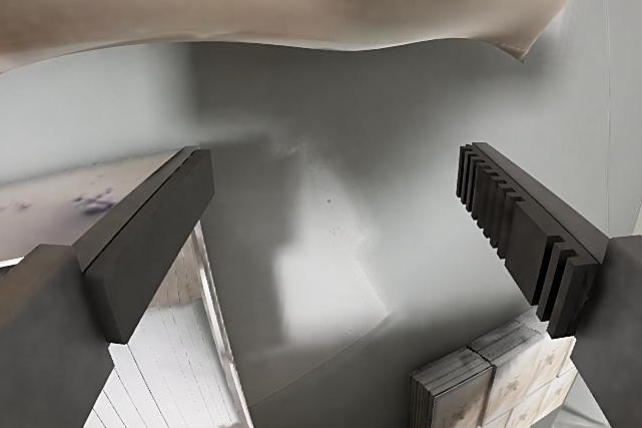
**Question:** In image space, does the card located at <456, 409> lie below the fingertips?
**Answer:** Yes.

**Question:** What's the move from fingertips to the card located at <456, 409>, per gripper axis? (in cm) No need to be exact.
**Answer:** Right by 10 cm / down by 23 cm / forward by 11 cm.

